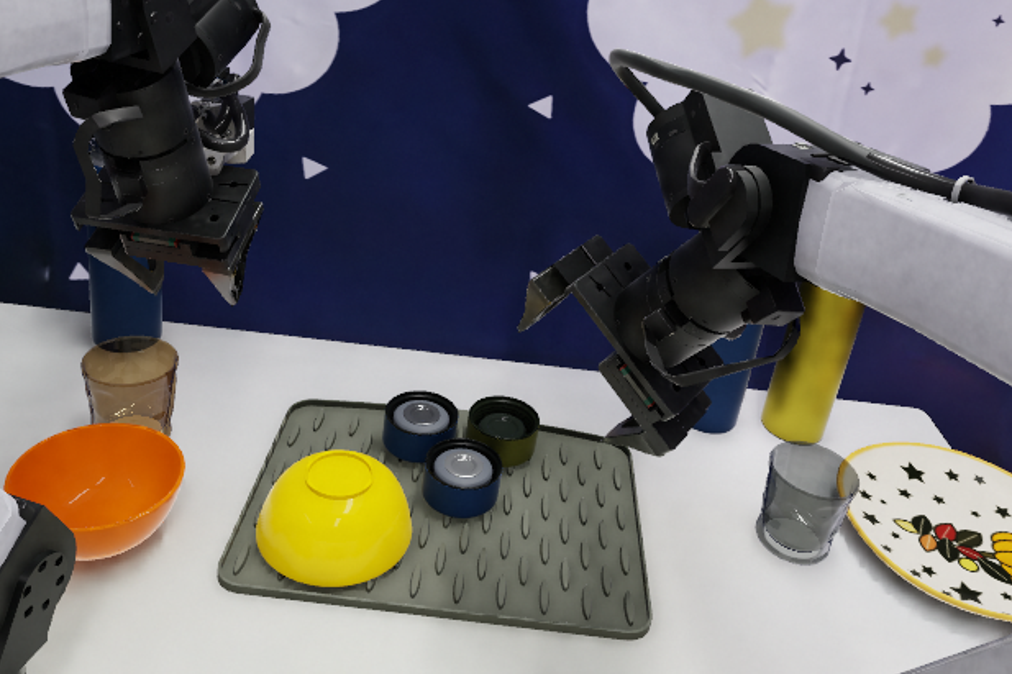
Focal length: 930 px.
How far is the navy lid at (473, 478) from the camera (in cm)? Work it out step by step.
True size ~ 6.4 cm
Opposite edges: (423, 478), (501, 478)
Size in pixels = 501 - 423 = 78 px
Depth = focal length * true size / size in pixels = 930 * 6.4 / 78 = 76.3 cm
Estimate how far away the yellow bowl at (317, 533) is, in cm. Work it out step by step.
True size ~ 11.2 cm
Opposite edges: (257, 518), (409, 518)
Size in pixels = 409 - 257 = 152 px
Depth = focal length * true size / size in pixels = 930 * 11.2 / 152 = 68.5 cm
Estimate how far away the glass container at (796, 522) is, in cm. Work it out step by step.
True size ~ 10.0 cm
Opposite edges: (795, 563), (819, 444)
Size in pixels = sqrt((819 - 795)**2 + (563 - 444)**2) = 121 px
Depth = focal length * true size / size in pixels = 930 * 10.0 / 121 = 76.9 cm
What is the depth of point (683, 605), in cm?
71.3
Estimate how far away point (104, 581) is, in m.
0.65
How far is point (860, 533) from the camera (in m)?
0.78
